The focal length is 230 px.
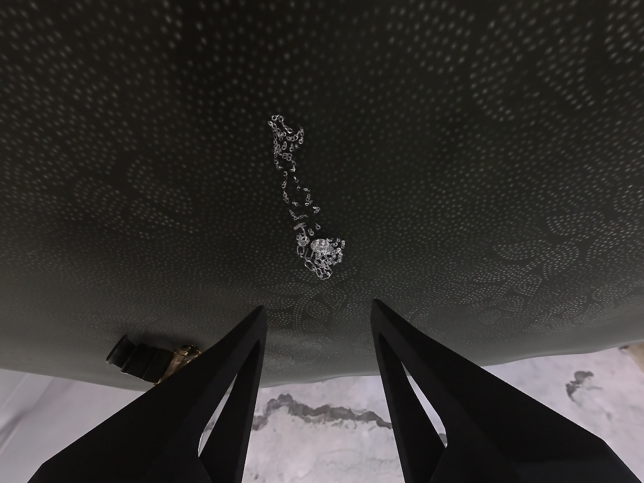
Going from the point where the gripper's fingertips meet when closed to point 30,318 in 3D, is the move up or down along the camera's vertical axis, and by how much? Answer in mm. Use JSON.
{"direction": "down", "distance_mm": 27}

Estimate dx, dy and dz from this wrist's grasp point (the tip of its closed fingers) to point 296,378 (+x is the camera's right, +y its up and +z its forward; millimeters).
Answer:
(-36, -168, 228)

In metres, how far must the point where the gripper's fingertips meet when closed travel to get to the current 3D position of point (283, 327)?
0.104

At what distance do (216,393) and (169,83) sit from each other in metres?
0.092

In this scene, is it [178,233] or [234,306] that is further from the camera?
[234,306]

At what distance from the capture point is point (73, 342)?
22.2cm

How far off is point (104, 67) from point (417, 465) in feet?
0.513

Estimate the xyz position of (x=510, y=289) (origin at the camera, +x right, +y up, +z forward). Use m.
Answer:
(0.141, -0.036, 0.173)

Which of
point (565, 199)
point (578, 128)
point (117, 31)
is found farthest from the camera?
point (565, 199)

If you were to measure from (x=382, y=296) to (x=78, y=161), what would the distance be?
17.9cm

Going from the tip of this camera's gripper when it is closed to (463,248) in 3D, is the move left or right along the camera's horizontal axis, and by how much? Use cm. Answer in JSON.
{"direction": "right", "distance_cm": 8.5}

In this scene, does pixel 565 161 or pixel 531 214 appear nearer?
pixel 565 161

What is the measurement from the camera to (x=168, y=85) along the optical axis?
73 mm

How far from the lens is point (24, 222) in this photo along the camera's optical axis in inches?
4.44

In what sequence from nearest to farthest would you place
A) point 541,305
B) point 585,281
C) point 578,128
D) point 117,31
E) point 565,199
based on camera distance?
1. point 117,31
2. point 578,128
3. point 565,199
4. point 585,281
5. point 541,305

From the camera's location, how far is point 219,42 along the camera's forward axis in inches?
2.57

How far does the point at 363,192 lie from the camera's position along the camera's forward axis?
10.5 cm

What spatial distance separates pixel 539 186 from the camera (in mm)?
105

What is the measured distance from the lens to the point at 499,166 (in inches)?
3.84

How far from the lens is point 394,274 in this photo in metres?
0.154

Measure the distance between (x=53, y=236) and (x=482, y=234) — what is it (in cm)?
22.9

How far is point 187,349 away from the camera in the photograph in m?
0.221

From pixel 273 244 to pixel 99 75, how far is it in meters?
0.088

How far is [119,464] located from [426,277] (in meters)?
0.158

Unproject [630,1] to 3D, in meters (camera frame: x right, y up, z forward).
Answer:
(0.083, 0.064, 0.062)

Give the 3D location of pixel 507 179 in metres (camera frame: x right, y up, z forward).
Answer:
(0.082, 0.027, 0.102)

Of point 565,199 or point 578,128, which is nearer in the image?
point 578,128
